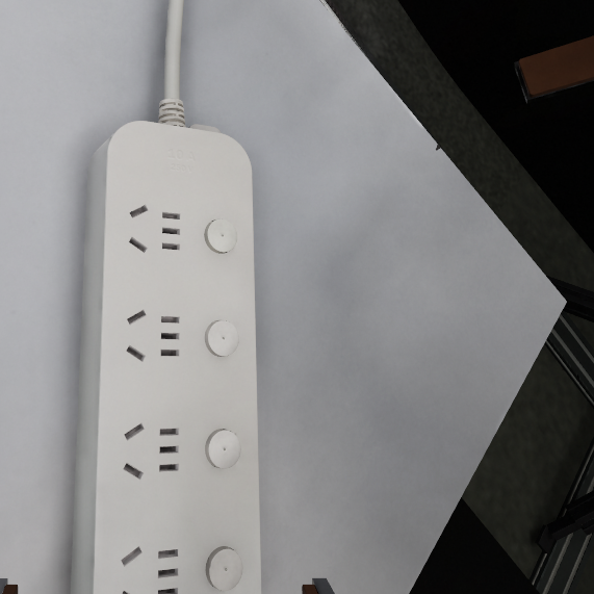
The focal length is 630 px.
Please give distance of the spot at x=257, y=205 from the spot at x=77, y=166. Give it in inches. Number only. 3.6
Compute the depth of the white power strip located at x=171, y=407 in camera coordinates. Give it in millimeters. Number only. 245
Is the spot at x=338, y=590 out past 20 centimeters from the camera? Yes
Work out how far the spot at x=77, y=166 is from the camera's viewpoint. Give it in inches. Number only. 10.2
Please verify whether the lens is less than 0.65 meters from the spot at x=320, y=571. Yes
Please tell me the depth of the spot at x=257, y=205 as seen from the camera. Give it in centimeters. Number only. 31.2
